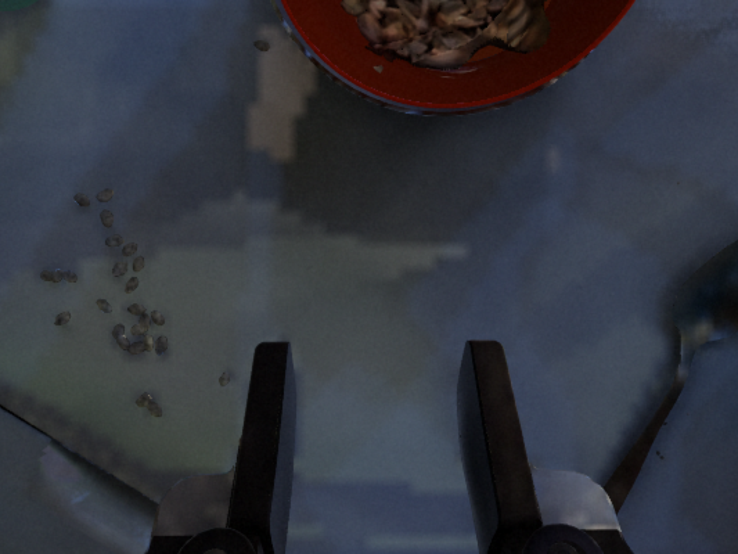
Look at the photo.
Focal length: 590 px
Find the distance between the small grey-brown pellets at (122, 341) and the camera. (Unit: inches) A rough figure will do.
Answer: About 11 inches.
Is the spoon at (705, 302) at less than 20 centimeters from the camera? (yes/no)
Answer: No.
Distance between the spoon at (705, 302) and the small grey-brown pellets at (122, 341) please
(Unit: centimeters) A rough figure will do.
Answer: About 26 centimeters.
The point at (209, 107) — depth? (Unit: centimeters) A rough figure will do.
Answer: About 25 centimeters.
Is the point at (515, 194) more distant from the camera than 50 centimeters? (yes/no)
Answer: No.
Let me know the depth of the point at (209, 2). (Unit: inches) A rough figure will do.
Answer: About 10 inches.
